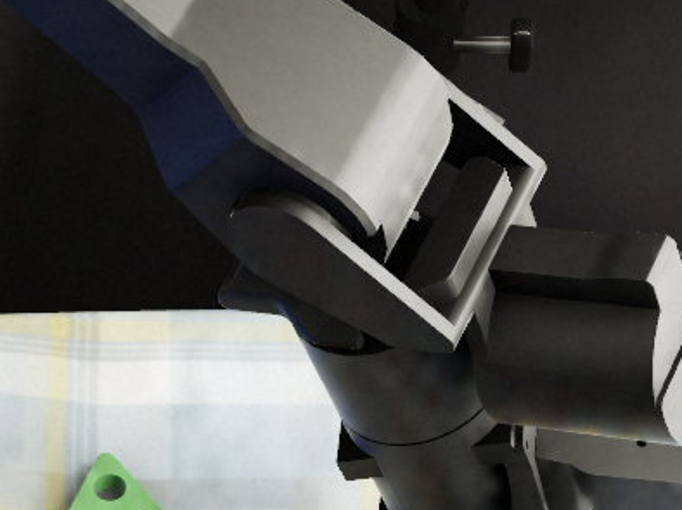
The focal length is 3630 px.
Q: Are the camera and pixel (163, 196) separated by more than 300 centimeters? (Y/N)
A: N
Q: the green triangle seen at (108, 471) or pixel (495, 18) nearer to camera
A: Looks like the green triangle seen at (108, 471).
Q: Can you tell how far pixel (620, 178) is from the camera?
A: About 187 centimeters from the camera.
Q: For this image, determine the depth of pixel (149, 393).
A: I'd estimate 137 centimeters.
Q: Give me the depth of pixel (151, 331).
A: Around 139 centimeters.
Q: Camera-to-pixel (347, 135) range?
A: That's 104 centimeters.
